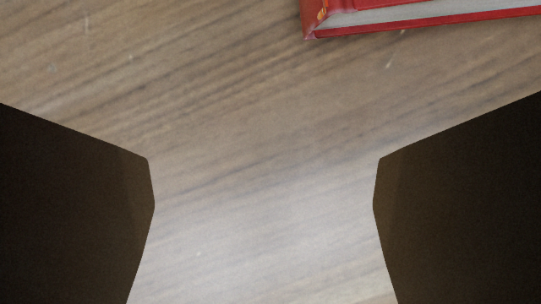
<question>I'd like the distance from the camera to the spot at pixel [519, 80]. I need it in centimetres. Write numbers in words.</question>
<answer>twenty-five centimetres</answer>
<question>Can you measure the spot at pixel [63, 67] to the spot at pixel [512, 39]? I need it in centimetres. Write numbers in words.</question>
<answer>twenty-two centimetres</answer>
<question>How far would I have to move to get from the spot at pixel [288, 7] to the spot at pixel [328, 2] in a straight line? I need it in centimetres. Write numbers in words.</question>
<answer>four centimetres</answer>
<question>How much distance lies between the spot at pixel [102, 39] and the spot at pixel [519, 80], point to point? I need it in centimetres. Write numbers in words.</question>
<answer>twenty centimetres</answer>
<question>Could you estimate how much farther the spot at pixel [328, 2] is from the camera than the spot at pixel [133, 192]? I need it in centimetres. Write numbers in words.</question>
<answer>fourteen centimetres</answer>
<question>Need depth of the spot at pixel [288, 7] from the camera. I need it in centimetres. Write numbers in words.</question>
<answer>twenty-six centimetres</answer>
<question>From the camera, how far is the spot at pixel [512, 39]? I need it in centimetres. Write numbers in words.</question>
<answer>twenty-five centimetres</answer>
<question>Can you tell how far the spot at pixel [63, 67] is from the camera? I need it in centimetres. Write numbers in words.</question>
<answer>twenty-seven centimetres</answer>
